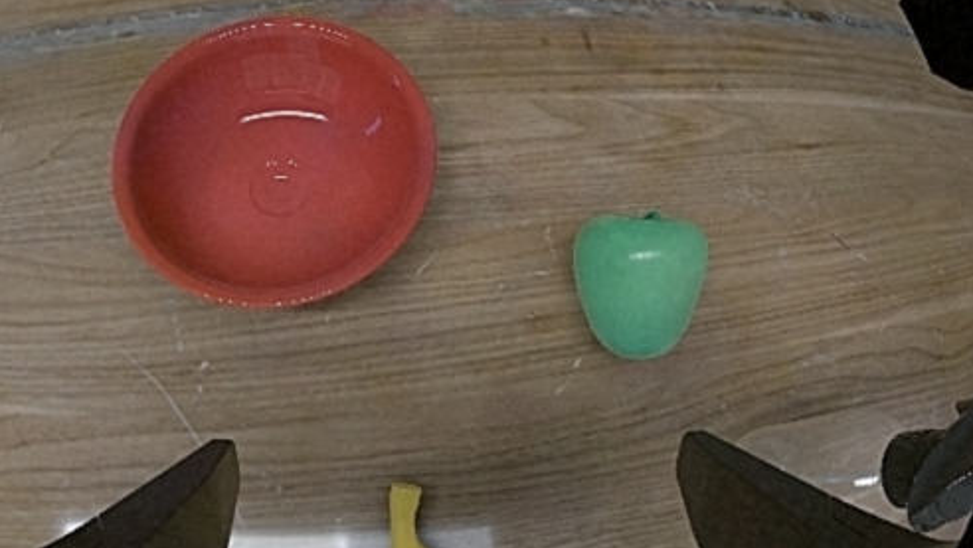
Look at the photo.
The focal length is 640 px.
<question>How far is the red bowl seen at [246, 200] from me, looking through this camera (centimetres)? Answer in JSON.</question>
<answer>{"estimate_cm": 34.0}</answer>
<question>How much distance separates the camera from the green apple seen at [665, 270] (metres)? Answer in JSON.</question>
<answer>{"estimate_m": 0.276}</answer>
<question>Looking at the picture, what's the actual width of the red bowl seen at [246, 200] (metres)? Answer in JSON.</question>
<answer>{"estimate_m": 0.161}</answer>
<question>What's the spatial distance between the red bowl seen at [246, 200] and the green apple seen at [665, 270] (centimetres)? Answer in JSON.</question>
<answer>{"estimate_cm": 21.9}</answer>
